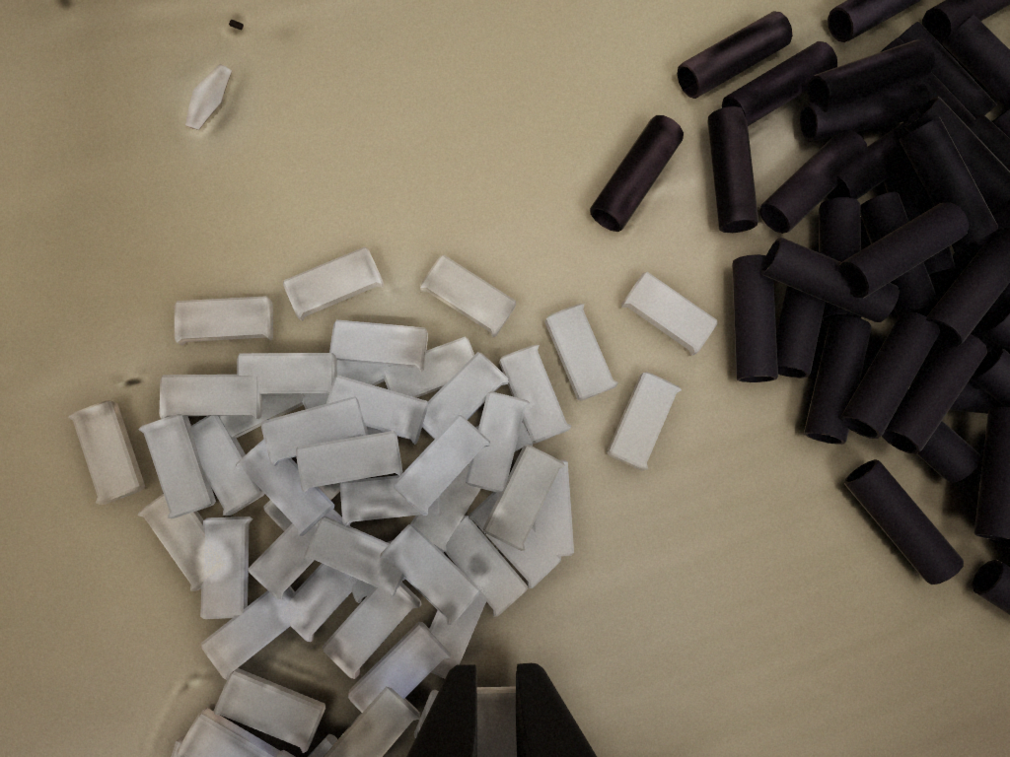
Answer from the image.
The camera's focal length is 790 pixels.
what length is the pale rectangular block @ (x=595, y=376)
(in m)
0.015 m

